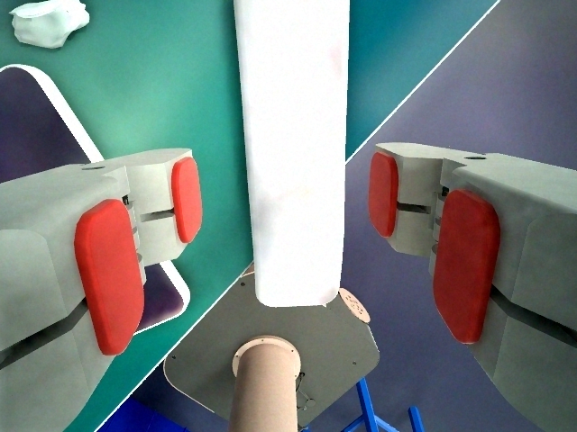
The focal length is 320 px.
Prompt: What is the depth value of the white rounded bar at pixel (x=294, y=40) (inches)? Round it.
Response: Estimated at 6 inches.

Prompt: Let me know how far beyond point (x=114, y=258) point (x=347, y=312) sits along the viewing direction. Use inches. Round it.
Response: By about 34 inches.

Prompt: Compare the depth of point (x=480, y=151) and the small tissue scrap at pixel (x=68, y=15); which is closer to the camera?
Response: Pretty sure it's the small tissue scrap at pixel (x=68, y=15).

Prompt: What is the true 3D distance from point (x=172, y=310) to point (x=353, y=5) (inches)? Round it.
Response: The distance is about 8 inches.

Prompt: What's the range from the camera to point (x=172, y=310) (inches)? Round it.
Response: Roughly 8 inches.

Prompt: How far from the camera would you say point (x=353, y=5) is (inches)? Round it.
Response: Looks like 6 inches.

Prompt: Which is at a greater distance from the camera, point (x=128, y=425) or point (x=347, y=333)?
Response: Looks like point (x=128, y=425).

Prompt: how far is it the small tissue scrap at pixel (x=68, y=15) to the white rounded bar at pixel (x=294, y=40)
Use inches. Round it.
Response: Approximately 4 inches.

